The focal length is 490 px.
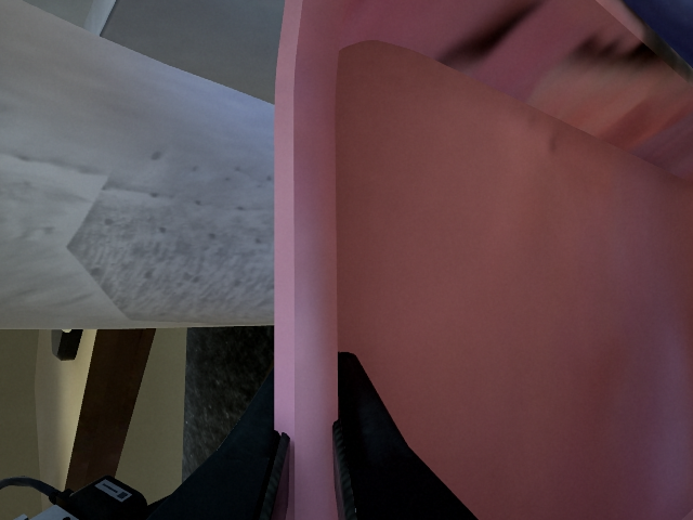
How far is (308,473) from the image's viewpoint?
66mm

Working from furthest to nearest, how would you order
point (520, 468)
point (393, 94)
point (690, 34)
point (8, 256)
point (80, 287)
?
point (80, 287)
point (8, 256)
point (690, 34)
point (520, 468)
point (393, 94)

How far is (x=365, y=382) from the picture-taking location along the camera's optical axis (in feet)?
0.275

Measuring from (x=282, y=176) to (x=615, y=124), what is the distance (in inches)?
7.68

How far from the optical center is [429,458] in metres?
0.136

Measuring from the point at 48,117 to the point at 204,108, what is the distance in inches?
3.57

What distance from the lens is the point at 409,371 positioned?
0.133 metres

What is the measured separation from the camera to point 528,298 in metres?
0.176

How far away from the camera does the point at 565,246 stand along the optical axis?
0.646 ft

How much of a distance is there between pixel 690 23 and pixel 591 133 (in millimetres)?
119

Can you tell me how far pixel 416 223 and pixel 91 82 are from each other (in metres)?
0.239

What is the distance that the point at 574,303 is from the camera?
0.198 m

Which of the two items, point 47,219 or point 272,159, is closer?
point 47,219

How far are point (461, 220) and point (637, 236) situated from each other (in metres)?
0.146

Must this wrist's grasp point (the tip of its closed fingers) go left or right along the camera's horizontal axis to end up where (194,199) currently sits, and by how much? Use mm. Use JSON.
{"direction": "left", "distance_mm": 100}

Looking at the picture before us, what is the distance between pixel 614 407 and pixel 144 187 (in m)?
0.294

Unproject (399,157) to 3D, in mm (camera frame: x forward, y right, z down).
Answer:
(137, 15, -29)

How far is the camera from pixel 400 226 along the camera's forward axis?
0.442 ft

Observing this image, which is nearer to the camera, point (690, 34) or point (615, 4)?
point (615, 4)

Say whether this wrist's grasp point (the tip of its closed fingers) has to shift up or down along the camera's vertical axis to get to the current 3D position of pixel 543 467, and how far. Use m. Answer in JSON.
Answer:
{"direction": "down", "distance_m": 0.049}

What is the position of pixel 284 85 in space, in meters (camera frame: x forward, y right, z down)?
(0.071, -0.009, -0.025)

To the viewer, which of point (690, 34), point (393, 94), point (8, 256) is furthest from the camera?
point (8, 256)

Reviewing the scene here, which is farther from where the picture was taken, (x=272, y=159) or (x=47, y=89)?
(x=272, y=159)

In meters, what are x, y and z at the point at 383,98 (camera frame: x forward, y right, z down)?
(0.134, 0.010, -0.044)

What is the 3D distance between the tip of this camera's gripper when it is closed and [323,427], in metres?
0.030

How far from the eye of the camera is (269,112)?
0.364 m

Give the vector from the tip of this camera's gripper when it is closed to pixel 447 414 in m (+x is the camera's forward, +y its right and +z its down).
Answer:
(0.043, 0.036, 0.021)
